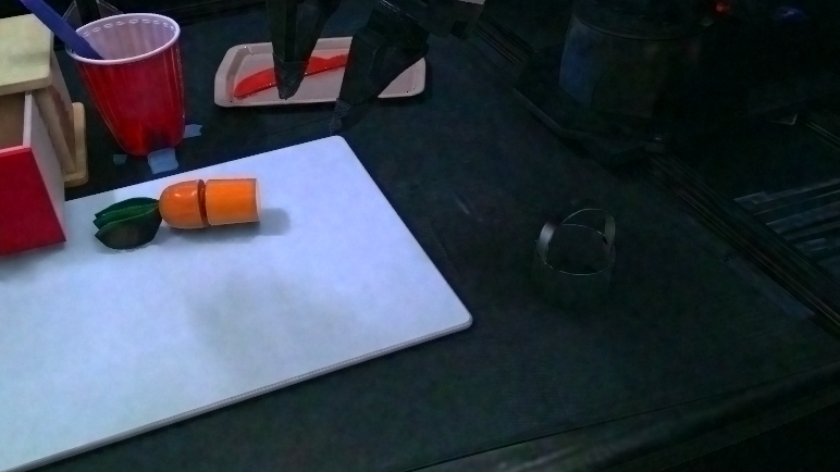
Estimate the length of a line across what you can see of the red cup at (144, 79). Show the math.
Physical span ≈ 13.2 cm
Endpoints: (110, 16), (179, 143)
Span in pixels = √((179 − 110)² + (143 − 16)²) = 145 px
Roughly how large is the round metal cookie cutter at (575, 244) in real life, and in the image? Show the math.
Physical span ≈ 8.1 cm
Endpoints: (568, 311), (581, 199)
Span in pixels = √((581 − 568)² + (311 − 199)²) = 113 px
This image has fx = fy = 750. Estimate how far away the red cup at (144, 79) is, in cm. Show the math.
Depth = focal length × physical span / span in pixels = 750 × 13.2 / 145 = 68.3 cm
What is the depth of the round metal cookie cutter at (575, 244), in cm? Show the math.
Depth = focal length × physical span / span in pixels = 750 × 8.1 / 113 = 53.8 cm
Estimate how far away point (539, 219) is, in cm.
61.3
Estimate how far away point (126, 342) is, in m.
0.524
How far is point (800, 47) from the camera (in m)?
0.703
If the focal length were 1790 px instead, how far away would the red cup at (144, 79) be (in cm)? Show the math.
Depth = focal length × physical span / span in pixels = 1790 × 13.2 / 145 = 163.0 cm
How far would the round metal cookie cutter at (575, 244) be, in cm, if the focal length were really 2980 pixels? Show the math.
Depth = focal length × physical span / span in pixels = 2980 × 8.1 / 113 = 213.6 cm
